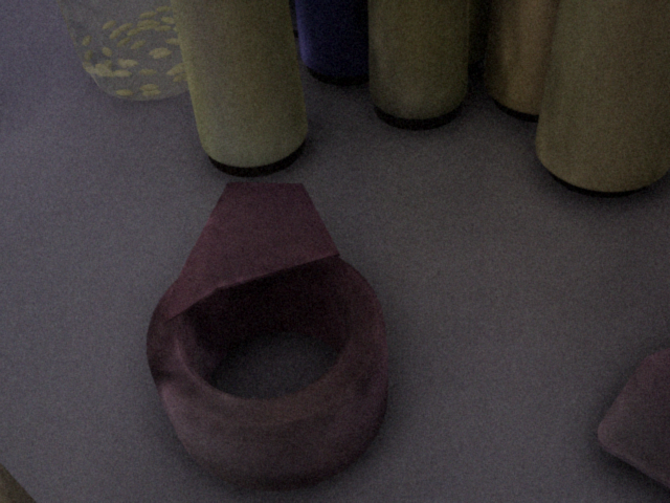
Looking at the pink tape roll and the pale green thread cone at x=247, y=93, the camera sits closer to the pink tape roll.
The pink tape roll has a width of 6 cm.
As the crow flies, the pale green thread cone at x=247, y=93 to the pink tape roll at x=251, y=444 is 13 cm.
